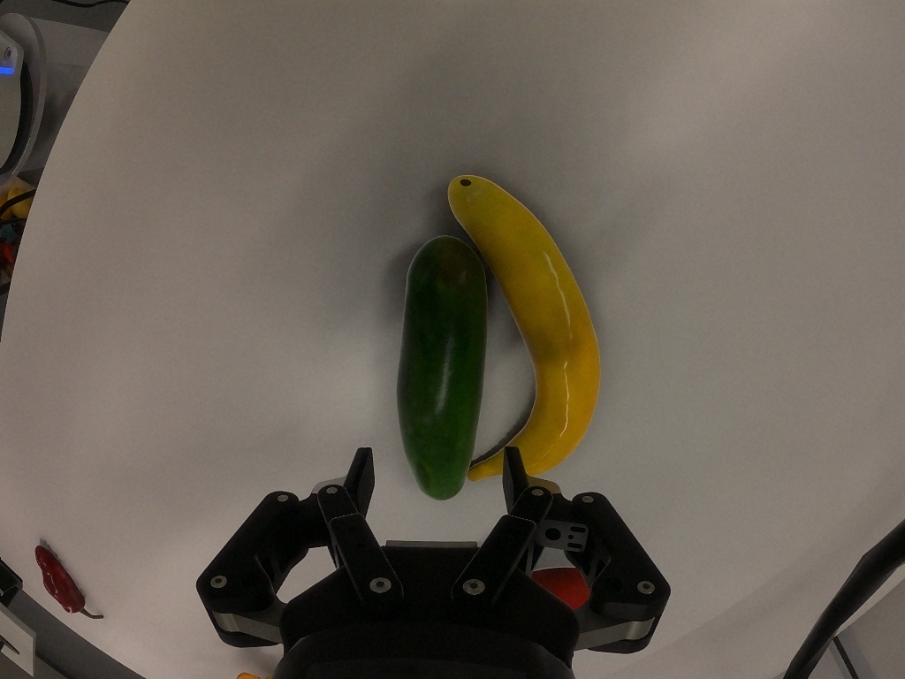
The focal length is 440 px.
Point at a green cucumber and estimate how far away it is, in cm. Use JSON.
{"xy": [460, 295], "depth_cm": 20.8}
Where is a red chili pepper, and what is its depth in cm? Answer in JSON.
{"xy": [70, 601], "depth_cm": 39.4}
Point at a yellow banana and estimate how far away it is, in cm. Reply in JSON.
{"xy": [537, 266], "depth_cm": 20.5}
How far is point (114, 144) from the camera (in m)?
0.20
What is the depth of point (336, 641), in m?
0.07
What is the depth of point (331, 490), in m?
0.15
